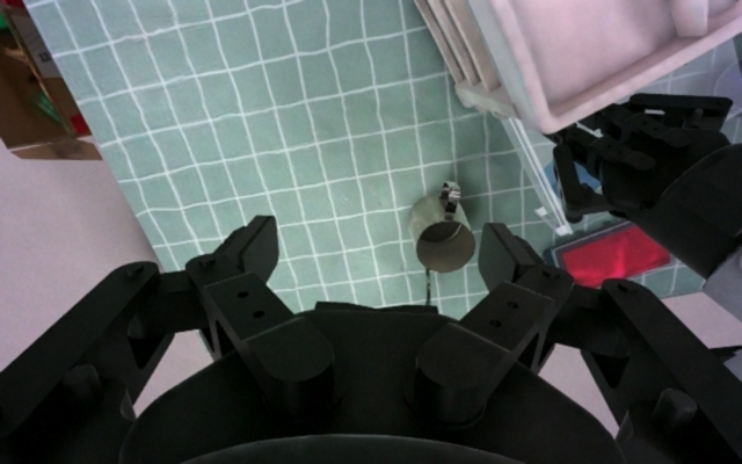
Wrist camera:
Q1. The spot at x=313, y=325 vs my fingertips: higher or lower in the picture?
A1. lower

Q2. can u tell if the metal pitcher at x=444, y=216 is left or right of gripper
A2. right

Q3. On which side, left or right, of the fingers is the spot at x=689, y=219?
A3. right

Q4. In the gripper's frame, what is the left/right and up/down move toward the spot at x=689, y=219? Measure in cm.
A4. right by 18.1cm; down by 1.4cm

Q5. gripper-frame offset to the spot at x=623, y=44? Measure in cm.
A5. right by 13.7cm; up by 7.8cm; forward by 9.1cm

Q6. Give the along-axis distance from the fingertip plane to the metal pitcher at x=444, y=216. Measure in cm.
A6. 21.2cm

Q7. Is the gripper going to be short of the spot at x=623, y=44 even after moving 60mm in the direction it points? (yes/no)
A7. yes

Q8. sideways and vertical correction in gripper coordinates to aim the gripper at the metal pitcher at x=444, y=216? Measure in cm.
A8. right by 6.8cm; down by 7.5cm

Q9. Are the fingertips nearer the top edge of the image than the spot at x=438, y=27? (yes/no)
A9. no

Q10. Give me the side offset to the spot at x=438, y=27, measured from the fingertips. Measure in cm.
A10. right by 5.6cm

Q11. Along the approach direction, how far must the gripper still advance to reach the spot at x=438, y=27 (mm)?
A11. 274mm

